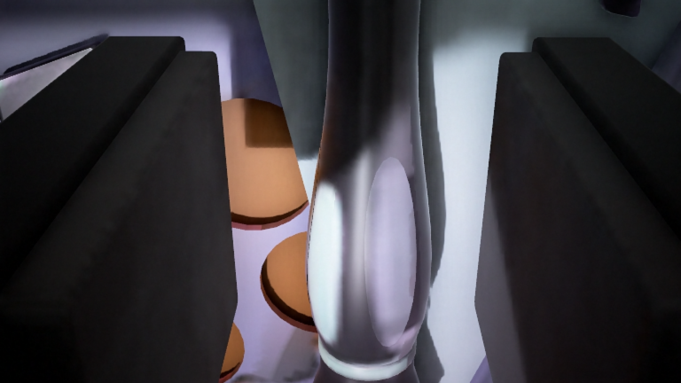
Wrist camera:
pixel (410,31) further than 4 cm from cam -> yes
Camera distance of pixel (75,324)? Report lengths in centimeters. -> It's about 3.1 cm away.
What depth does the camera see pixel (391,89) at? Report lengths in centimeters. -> Pixel (391,89) sits about 7.4 cm away.
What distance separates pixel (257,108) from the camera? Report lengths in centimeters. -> I'd estimate 9.0 cm.
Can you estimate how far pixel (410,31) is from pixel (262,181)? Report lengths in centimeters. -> They're about 3.2 cm apart.
